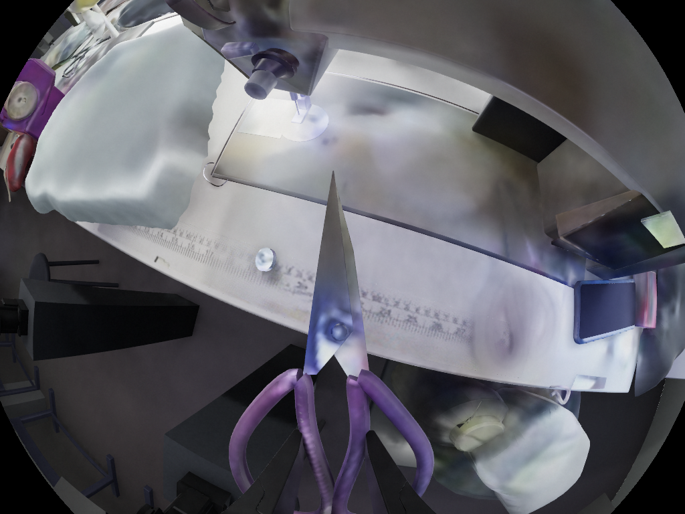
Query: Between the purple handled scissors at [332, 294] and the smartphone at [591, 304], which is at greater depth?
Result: smartphone
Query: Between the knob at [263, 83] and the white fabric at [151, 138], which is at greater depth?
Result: white fabric
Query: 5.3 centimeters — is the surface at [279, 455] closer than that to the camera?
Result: nope
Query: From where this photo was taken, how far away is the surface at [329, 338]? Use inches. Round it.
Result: 4
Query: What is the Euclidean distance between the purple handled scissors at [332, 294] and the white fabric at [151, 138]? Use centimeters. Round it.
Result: 26
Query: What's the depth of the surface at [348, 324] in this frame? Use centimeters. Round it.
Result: 11
